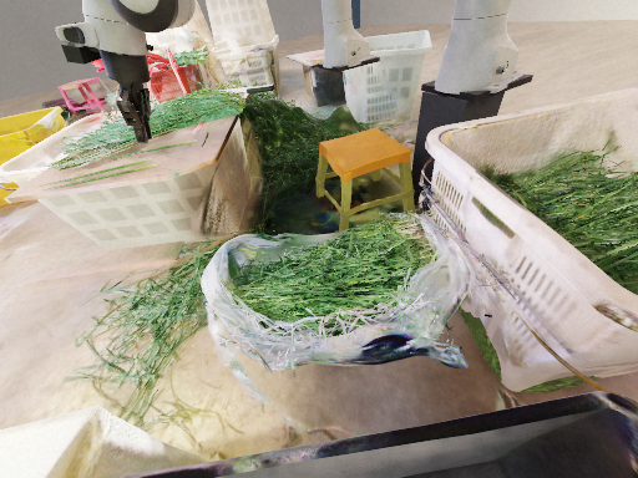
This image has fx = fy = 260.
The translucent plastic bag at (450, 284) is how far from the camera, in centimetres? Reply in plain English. From where the picture was taken, the translucent plastic bag at (450, 284) is about 38.5 centimetres away.
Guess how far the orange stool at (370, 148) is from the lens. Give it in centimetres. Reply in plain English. Along the camera's viewing axis, the orange stool at (370, 148) is 79.7 centimetres out.
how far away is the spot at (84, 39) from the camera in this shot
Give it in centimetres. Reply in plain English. The picture puts the spot at (84, 39) at a depth of 45.0 centimetres.
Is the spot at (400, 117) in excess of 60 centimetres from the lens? Yep.
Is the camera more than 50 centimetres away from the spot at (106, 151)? Yep.
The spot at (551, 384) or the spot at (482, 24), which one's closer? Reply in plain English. Weighing the spot at (482, 24) against the spot at (551, 384) for camera distance, the nearer is the spot at (551, 384).
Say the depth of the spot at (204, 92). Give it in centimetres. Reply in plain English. The camera sees the spot at (204, 92) at a depth of 72.3 centimetres.
